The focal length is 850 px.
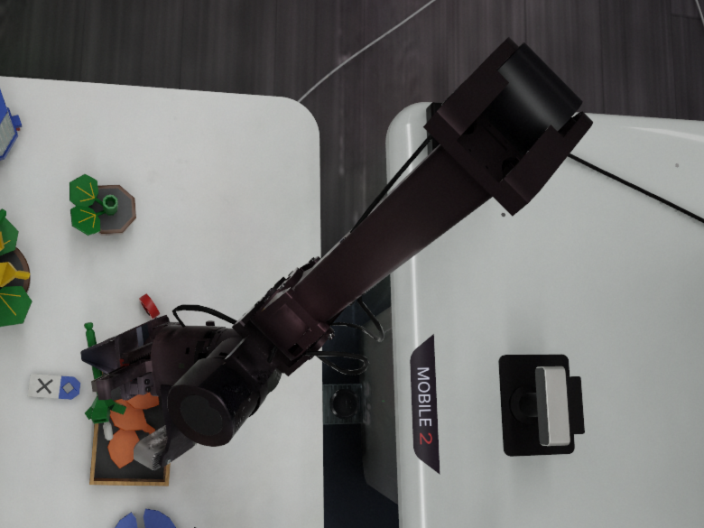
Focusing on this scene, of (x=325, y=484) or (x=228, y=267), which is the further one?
(x=325, y=484)

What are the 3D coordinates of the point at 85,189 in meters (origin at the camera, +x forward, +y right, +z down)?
(0.870, -0.277, -0.078)

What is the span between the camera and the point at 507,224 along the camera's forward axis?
0.977 m

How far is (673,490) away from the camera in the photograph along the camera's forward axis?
982mm

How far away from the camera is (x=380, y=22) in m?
1.805

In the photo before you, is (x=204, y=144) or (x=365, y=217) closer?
(x=365, y=217)

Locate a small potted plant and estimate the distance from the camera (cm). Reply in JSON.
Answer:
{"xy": [97, 217], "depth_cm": 87.6}

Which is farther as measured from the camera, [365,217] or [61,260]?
[61,260]

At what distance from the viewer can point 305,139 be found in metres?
1.014

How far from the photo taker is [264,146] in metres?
0.999

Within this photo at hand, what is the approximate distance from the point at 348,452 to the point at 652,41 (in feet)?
3.974

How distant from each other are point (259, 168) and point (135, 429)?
0.328 m

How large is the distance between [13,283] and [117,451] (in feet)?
0.684

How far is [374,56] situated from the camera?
178.9 centimetres

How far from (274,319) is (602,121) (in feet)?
1.846

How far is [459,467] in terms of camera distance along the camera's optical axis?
3.004ft

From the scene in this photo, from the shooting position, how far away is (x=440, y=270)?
94.5 cm

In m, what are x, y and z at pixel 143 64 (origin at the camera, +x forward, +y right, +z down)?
(1.648, -0.410, -0.393)
